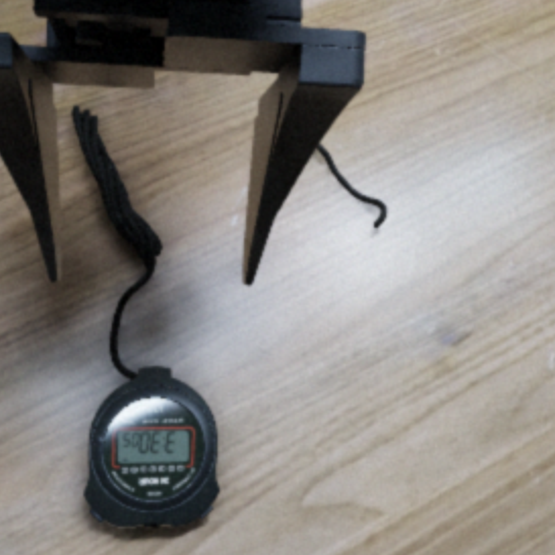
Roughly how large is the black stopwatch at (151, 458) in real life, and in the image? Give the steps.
Physical size ~ 7.1 cm
Edges: (151, 365), (151, 526)
Size in pixels = 526 - 365 = 161 px
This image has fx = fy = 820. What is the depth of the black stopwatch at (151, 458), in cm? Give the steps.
Depth = focal length * physical size / size in pixels = 820 * 7.1 / 161 = 36.2 cm
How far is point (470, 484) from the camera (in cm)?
40.3
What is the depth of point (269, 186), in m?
0.300
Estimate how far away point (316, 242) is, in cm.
43.7
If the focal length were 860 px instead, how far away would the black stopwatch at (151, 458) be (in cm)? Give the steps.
Depth = focal length * physical size / size in pixels = 860 * 7.1 / 161 = 37.9 cm
